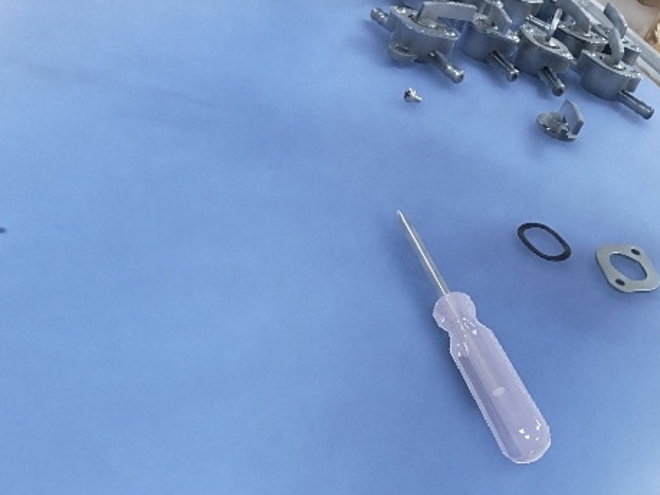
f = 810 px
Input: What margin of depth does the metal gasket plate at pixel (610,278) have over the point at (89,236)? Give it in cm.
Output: 5
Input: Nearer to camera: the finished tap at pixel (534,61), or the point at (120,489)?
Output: point at (120,489)
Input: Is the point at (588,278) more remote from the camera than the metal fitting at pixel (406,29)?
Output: No
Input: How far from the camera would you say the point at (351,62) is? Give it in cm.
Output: 31
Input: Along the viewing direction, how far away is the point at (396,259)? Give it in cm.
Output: 22
